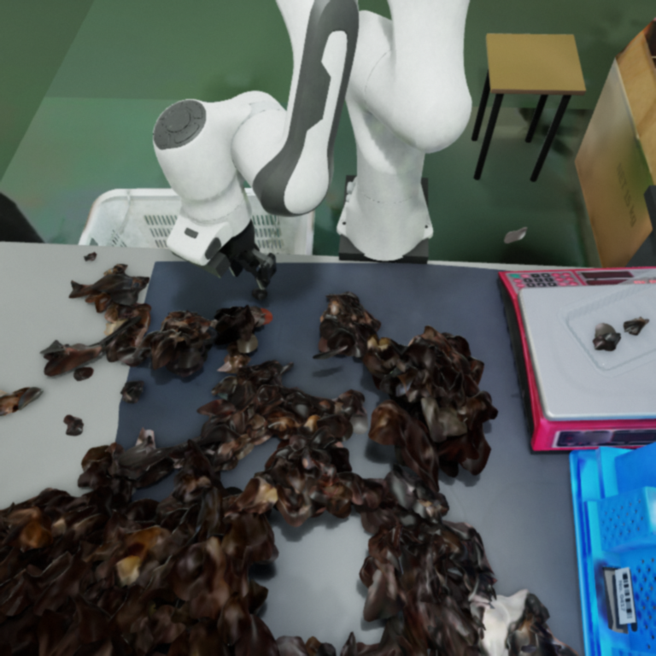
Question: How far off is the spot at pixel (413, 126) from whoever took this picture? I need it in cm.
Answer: 69.7 cm

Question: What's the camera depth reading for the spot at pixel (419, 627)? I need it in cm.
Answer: 70.9 cm

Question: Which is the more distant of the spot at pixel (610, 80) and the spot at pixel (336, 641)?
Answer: The spot at pixel (610, 80)

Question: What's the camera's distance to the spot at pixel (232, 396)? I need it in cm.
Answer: 90.0 cm

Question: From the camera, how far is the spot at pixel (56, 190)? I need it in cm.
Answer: 220.3 cm

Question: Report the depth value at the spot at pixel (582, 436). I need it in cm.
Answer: 80.1 cm

